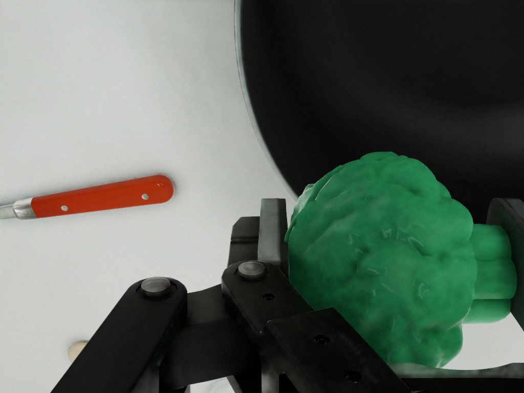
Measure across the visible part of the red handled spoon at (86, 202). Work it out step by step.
Physical size ≈ 1.5 cm
Edge pixels: (85, 187), (88, 212)
Apparent size = √((88 − 85)² + (212 − 187)²) = 25 px
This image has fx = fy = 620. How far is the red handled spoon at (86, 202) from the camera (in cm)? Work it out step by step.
Depth = focal length × physical size ÷ apparent size = 620 × 1.5 ÷ 25 = 37.2 cm
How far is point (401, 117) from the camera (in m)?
0.33
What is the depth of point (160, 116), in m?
0.34
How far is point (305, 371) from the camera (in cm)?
8.8
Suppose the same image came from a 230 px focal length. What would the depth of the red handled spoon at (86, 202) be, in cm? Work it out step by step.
Depth = focal length × physical size ÷ apparent size = 230 × 1.5 ÷ 25 = 13.8 cm
